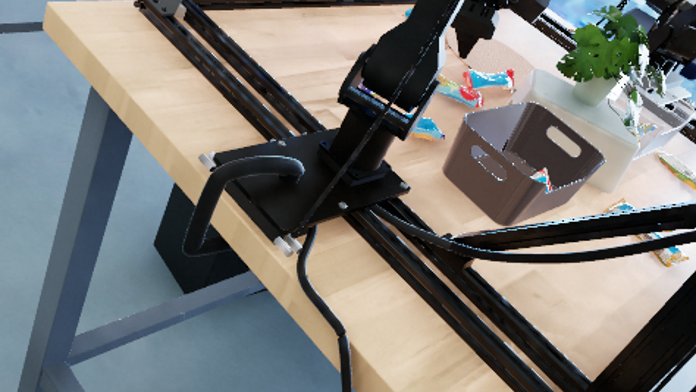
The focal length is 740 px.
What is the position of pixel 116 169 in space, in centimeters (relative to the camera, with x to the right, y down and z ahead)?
(-32.7, -3.8, 104.9)

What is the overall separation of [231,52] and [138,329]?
68.6 centimetres

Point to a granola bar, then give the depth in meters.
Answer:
(458,96), 1.128 meters

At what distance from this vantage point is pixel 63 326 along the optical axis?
4.020 feet

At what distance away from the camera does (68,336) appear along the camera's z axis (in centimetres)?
125.5

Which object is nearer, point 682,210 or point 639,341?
point 682,210

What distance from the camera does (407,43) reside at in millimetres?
756

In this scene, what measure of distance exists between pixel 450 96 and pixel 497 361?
20.64 inches

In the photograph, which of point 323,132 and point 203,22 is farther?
point 203,22

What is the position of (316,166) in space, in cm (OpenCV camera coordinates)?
(-3.5, -3.2, 81.0)

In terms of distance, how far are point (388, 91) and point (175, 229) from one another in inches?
46.33

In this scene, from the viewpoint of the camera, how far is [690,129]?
1.43 metres

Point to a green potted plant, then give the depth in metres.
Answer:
[601, 63], 1.019 metres

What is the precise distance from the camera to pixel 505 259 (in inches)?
28.55

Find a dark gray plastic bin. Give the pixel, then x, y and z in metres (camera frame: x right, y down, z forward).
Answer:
(498, 132), at (0.208, -0.088, 1.021)

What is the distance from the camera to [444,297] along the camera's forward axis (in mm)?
735

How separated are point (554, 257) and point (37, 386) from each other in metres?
0.98

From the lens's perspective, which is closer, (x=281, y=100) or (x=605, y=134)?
(x=281, y=100)

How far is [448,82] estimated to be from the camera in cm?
113.4

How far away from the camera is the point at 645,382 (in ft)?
2.21
